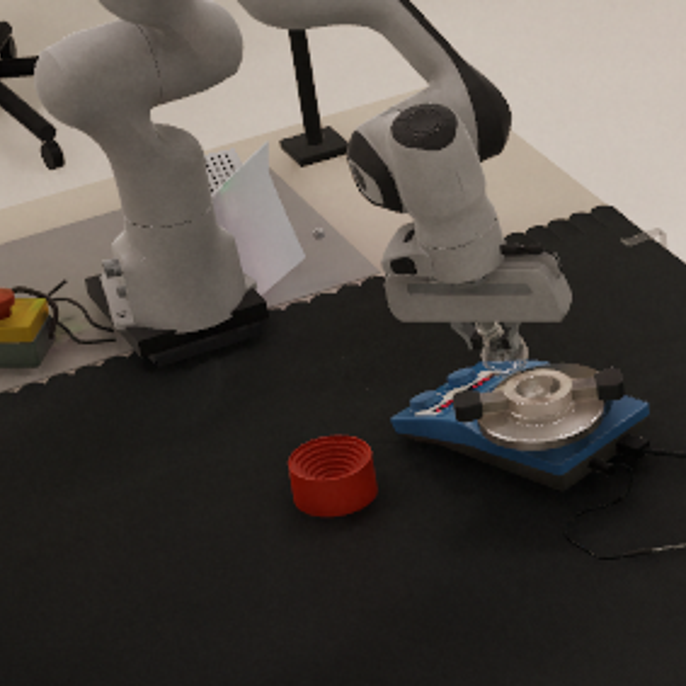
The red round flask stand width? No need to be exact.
9 cm
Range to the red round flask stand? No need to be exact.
315 cm
